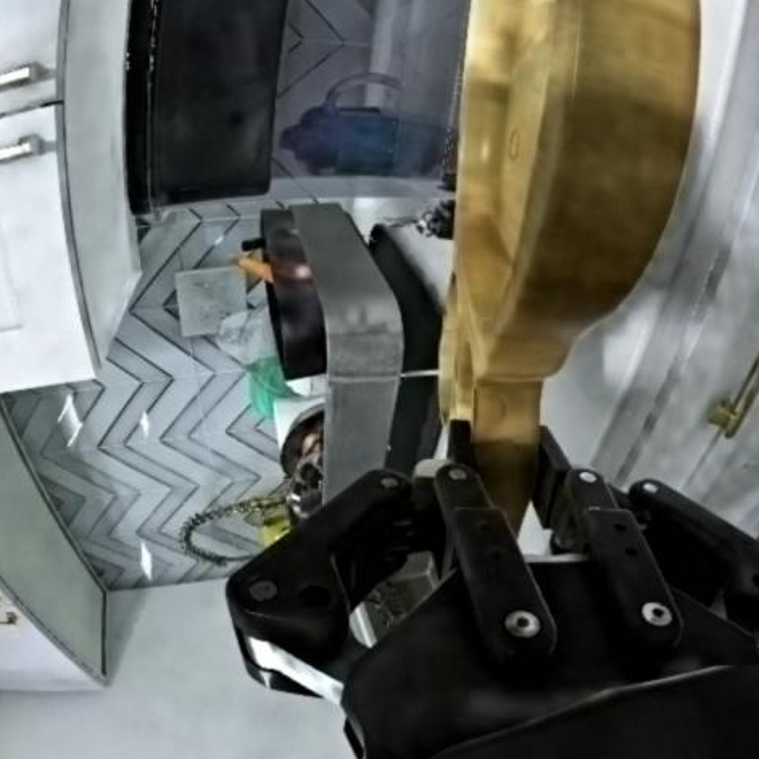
Find the left/right offset of the black container lid at (137,179) relative to the tips of the gripper. Give it in inches. No need to be exact.
Answer: 7 inches left, roughly.
Estimate how much forward motion is left before the fingertips come level with the dish rack at (347,294). Give it in inches. No need to be exact.
Answer: About 9 inches.
Operator question: is the dish rack at (347,294) on the right of the gripper? Reply YES or NO.
Answer: NO
need the TCP aimed at the dish rack at (347,294), camera frame up or down?
Answer: The answer is up.
what's the forward distance to the black container lid at (137,179) from the fingertips along the approach axis
Give it in inches. No need to be exact.
Answer: Around 3 inches to go.
